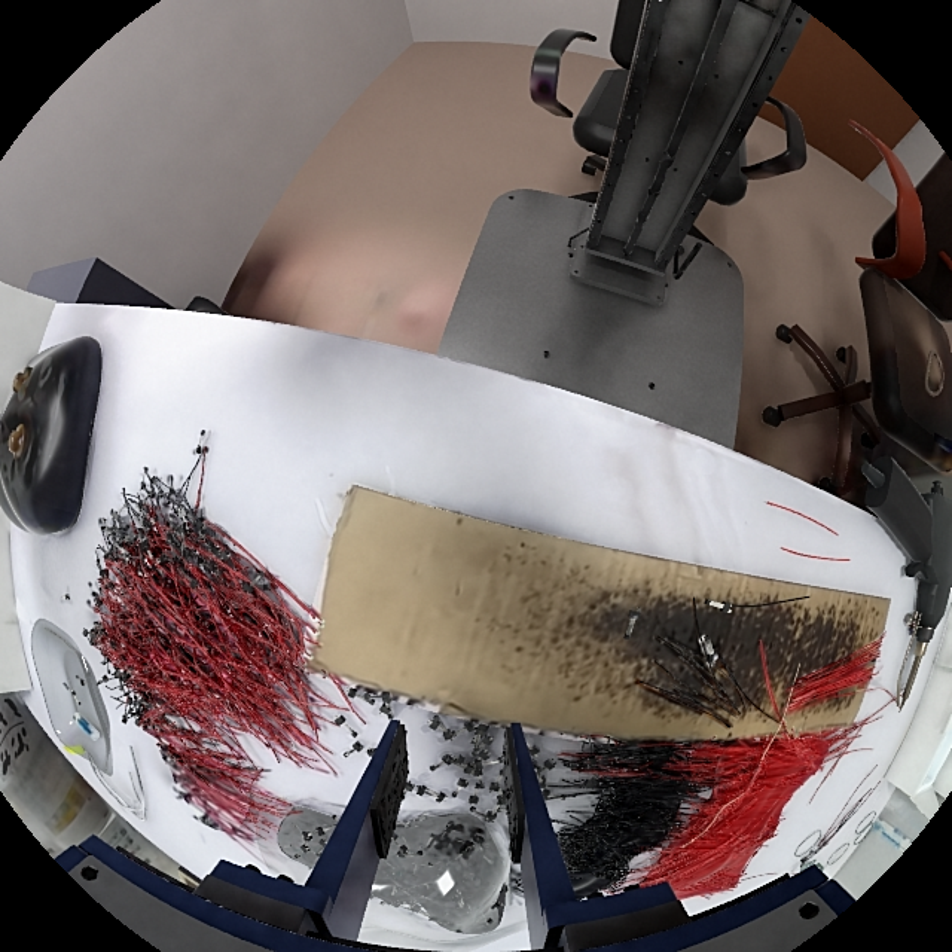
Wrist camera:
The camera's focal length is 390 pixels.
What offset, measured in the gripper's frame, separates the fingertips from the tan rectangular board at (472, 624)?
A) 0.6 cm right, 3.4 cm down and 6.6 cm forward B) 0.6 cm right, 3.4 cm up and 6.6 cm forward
B
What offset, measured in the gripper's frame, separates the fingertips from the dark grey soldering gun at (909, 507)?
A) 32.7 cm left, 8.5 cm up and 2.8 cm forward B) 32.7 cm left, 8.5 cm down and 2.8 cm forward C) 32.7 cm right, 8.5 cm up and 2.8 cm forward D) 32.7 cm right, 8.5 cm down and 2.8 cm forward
C
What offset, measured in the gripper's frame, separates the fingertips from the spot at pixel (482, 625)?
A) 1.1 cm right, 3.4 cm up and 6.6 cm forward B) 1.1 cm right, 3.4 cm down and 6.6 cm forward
A
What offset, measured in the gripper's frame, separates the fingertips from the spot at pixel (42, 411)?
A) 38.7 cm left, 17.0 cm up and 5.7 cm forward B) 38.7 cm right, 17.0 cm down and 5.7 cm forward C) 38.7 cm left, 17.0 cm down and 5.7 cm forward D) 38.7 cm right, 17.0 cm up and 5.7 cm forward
A
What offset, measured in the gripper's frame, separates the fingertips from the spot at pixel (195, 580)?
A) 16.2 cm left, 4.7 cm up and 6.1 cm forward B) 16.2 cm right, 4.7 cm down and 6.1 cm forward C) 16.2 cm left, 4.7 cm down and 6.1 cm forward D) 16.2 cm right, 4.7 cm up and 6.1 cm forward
A
